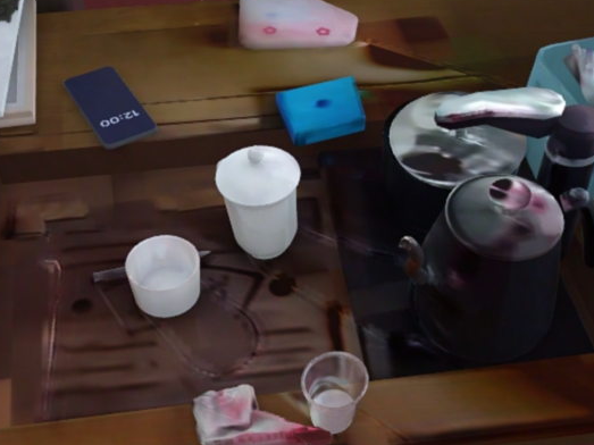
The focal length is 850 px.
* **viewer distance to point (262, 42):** 116.9 centimeters
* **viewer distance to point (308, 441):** 73.2 centimeters
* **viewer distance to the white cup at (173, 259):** 94.6 centimeters
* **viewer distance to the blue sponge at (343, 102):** 106.1 centimeters
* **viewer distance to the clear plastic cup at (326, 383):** 77.6 centimeters
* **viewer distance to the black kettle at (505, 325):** 82.1 centimeters
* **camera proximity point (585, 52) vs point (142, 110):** Point (585, 52)
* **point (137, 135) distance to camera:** 103.6 centimeters
